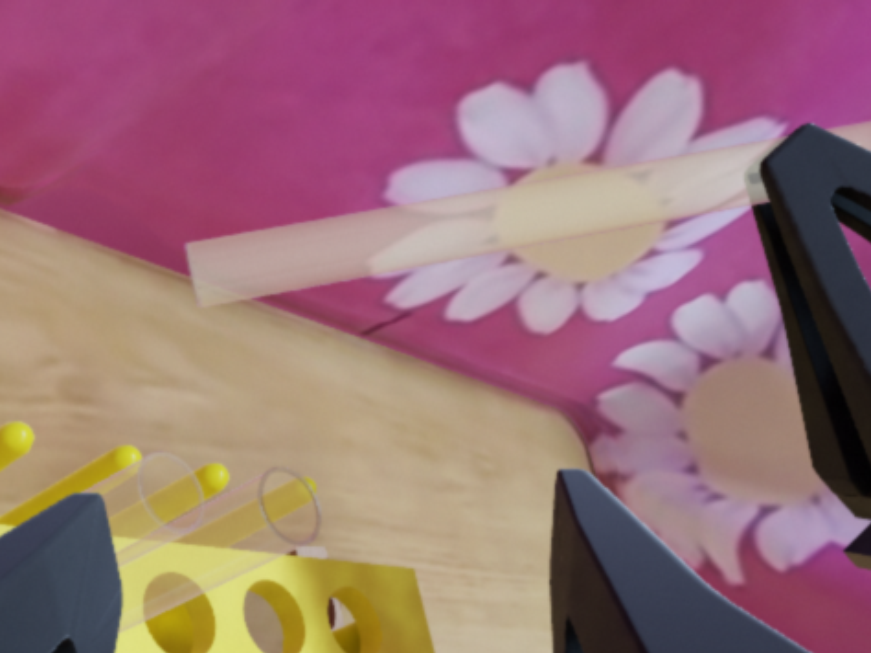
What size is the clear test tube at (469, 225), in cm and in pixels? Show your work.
True size ≈ 12.1 cm
Edge pixels: (189, 276), (760, 174)
Apparent size = sqrt((760 - 189)^2 + (276 - 174)^2) = 580 px
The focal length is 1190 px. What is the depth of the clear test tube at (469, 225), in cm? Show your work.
Distance from the camera = focal length * true size / apparent size = 1190 * 12.1 / 580 = 24.8 cm
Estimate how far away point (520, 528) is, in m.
0.621
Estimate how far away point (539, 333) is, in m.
0.585
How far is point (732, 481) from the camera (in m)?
0.651
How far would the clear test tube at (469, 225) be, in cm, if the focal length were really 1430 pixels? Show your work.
Distance from the camera = focal length * true size / apparent size = 1430 * 12.1 / 580 = 29.8 cm
